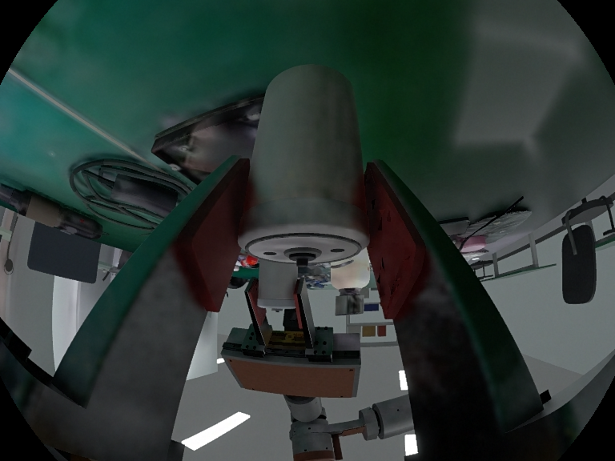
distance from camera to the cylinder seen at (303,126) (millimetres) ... 57
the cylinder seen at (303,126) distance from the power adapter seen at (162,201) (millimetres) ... 238
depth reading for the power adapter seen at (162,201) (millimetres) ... 230
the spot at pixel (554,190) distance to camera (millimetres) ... 202
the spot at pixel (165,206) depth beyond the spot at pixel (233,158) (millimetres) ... 165
